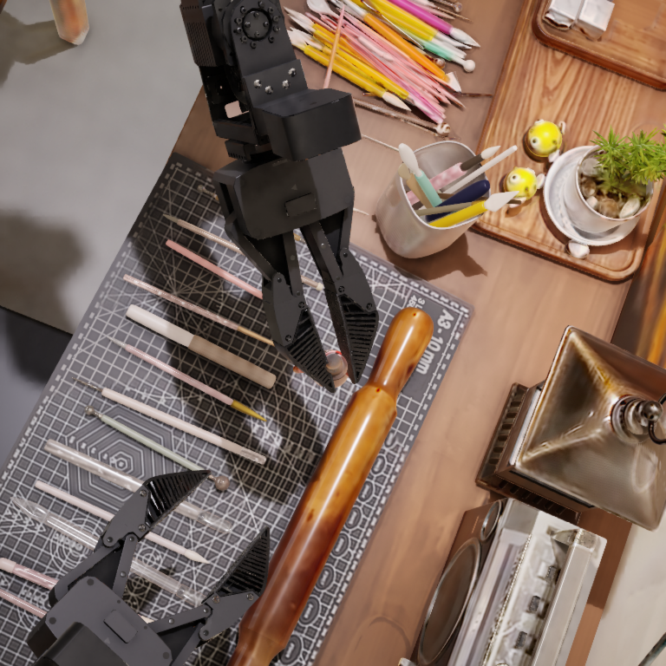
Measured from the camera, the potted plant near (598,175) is 4.0 feet away.
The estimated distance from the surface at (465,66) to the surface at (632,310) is 0.9 feet.
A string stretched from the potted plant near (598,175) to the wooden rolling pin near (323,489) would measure 1.2 feet.
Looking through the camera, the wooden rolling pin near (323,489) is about 3.7 feet away.
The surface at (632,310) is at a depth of 4.0 feet.
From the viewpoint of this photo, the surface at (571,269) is 4.1 feet away.
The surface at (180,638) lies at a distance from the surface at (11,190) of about 3.8 feet.
